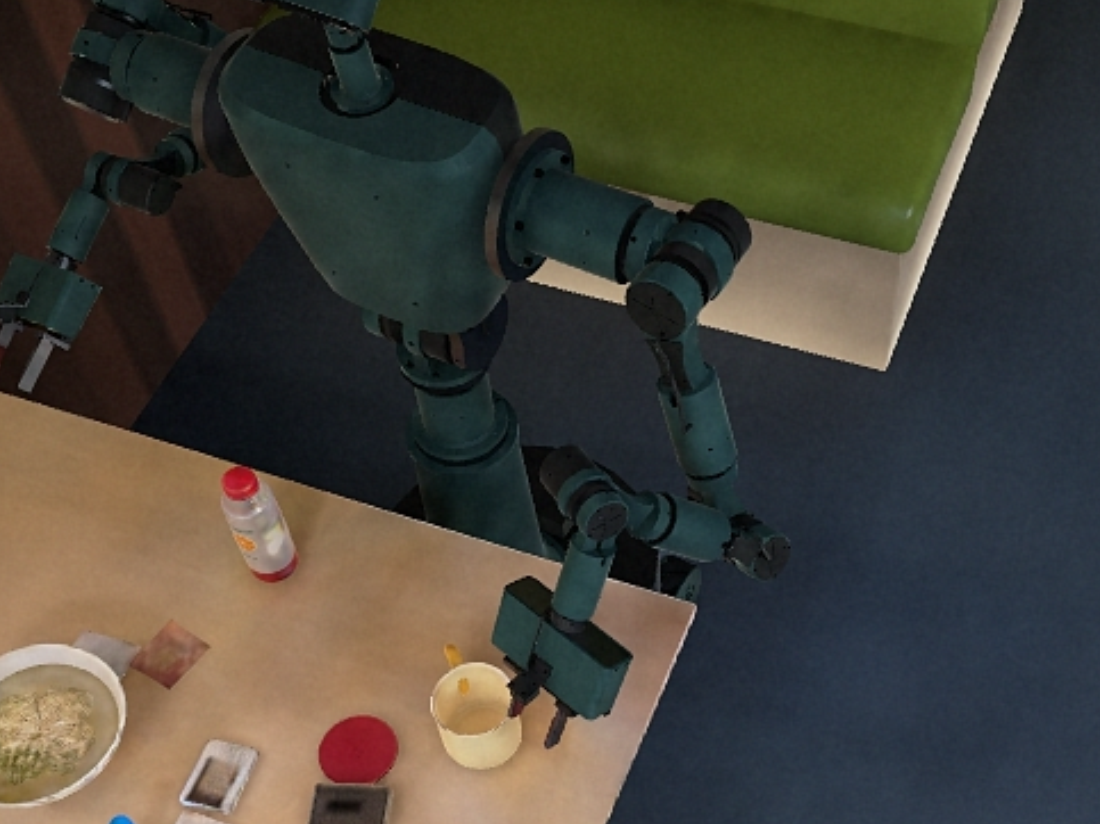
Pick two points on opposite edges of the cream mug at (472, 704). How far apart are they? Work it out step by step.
True size ≈ 14.5 cm
Edge pixels: (457, 646), (489, 766)
Size in pixels = √((489 - 457)² + (766 - 646)²) = 124 px
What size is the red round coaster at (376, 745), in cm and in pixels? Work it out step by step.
True size ≈ 9.3 cm
Edge pixels: (319, 748), (397, 748)
Size in pixels = 397 - 319 = 78 px
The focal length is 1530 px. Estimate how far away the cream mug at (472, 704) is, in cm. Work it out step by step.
Depth = focal length × true size / size in pixels = 1530 × 14.5 / 124 = 178.9 cm
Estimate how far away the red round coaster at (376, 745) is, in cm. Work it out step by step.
Depth = focal length × true size / size in pixels = 1530 × 9.3 / 78 = 182.4 cm
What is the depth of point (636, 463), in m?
2.965
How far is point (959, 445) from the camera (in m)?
2.971
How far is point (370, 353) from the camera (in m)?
3.135
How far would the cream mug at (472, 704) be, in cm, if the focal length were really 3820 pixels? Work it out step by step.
Depth = focal length × true size / size in pixels = 3820 × 14.5 / 124 = 446.7 cm
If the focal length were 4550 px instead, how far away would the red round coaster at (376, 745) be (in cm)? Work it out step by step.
Depth = focal length × true size / size in pixels = 4550 × 9.3 / 78 = 542.5 cm
